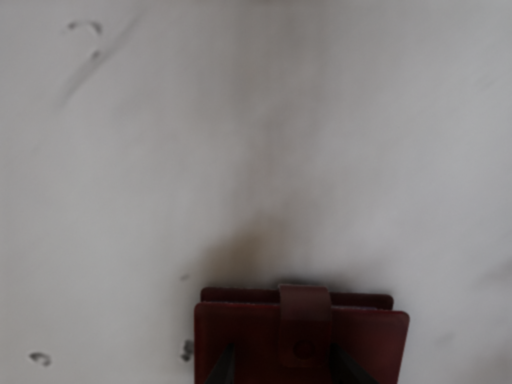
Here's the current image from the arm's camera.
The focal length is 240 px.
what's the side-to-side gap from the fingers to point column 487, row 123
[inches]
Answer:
3.8 inches to the right
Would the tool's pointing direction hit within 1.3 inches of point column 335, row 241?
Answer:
No
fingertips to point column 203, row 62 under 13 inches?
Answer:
Yes
